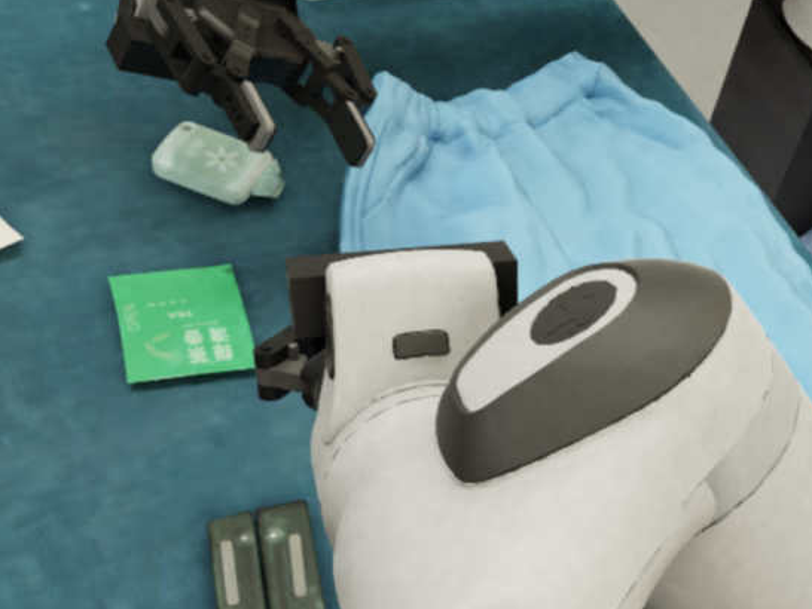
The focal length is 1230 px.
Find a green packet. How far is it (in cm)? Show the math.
Position in the image: (211, 331)
Edges: (120, 329), (245, 314)
Size in the image = sqrt((245 - 120)^2 + (329 - 314)^2) = 126 px
True size ≈ 8.3 cm
Distance from the camera = focal length * true size / size in the image = 1230 * 8.3 / 126 = 81.0 cm
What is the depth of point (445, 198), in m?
0.955
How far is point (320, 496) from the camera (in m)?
0.474
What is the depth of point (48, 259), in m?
0.870
